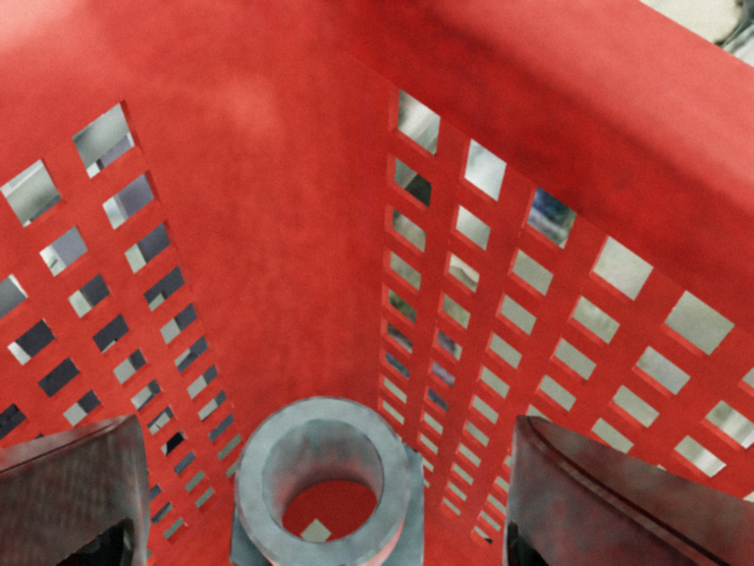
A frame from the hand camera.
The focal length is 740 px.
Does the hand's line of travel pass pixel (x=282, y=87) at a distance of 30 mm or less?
Nope.

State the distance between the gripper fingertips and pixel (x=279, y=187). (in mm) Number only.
38

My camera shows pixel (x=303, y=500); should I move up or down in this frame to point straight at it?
down

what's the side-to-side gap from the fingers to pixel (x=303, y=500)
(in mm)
10 left

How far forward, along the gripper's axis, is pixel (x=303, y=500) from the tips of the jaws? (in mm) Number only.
67

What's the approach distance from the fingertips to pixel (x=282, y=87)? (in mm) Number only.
17

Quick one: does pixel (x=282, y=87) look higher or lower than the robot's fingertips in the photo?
Higher.

